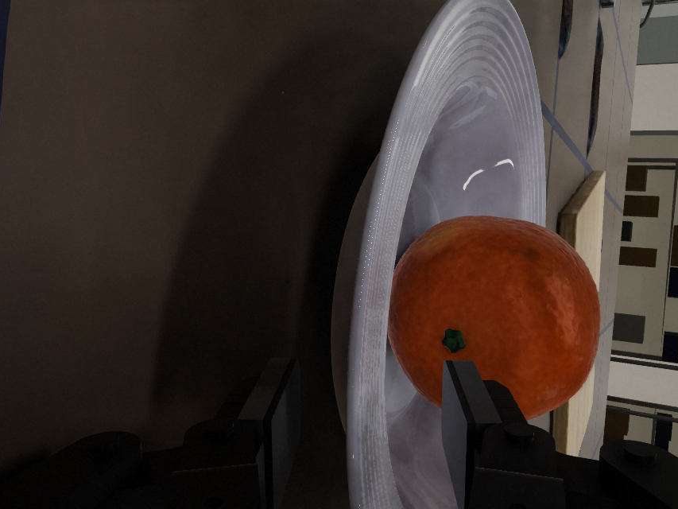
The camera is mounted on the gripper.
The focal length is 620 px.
Could you estimate how far the point at column 117, row 91 is from the camera (m)?
0.119 metres
What's the range from the camera to the point at column 223, row 396 (m)?
0.156 metres
Please report the distance between the lens and the point at column 354, row 313. In m, please.
0.132 metres
